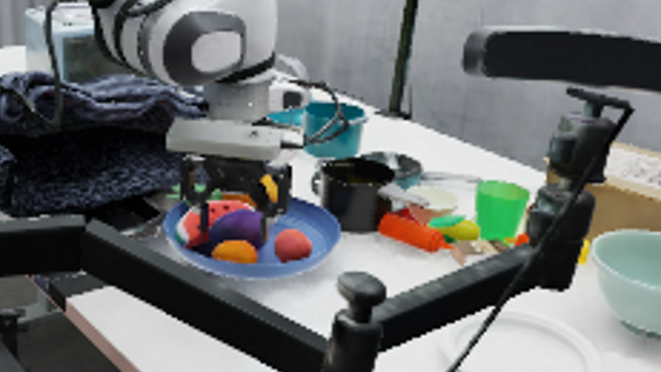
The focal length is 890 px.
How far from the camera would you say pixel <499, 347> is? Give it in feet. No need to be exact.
4 ft

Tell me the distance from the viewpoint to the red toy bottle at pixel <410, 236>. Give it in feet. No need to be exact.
4 ft

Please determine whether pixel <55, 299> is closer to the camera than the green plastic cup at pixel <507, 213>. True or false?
true

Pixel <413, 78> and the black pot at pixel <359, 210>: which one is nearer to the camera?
the black pot at pixel <359, 210>

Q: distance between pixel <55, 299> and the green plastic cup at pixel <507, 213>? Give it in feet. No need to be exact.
2 ft

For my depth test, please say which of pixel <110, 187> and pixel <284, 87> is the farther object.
pixel <110, 187>

